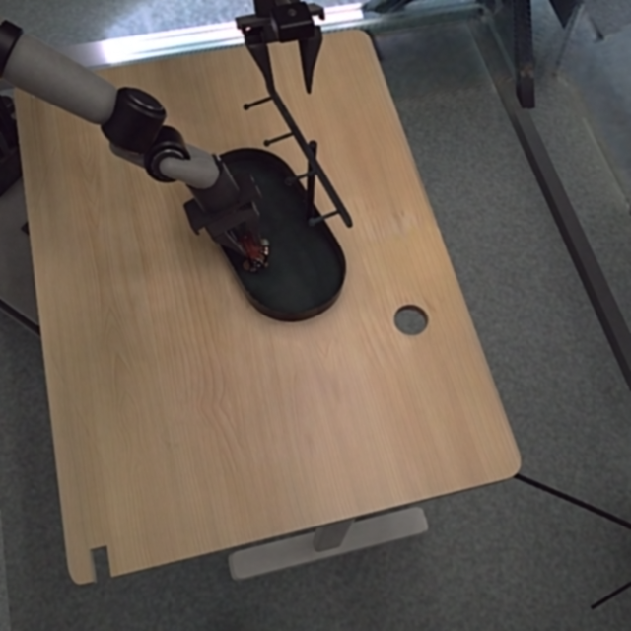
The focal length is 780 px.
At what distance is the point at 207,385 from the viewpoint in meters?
1.069

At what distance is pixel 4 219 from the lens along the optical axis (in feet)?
5.585

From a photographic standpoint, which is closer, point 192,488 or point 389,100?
point 192,488

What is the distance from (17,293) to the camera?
1.635 m

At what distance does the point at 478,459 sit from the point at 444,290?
254 mm

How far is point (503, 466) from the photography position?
3.411 feet

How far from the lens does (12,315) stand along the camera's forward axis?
5.641 ft

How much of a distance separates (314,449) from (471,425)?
218 millimetres

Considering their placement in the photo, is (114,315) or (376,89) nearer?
(114,315)

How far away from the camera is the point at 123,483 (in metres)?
1.009

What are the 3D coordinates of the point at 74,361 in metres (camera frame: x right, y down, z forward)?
(-0.333, 0.063, 1.075)

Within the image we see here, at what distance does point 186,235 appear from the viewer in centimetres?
116.6

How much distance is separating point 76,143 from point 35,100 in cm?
11.2

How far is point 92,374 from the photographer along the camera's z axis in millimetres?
1069

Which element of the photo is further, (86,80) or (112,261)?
(112,261)

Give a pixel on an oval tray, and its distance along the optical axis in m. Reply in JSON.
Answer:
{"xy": [300, 227], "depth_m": 1.176}

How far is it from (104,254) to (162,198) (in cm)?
12.6

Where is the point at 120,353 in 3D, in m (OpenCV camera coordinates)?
(-0.271, 0.053, 1.083)
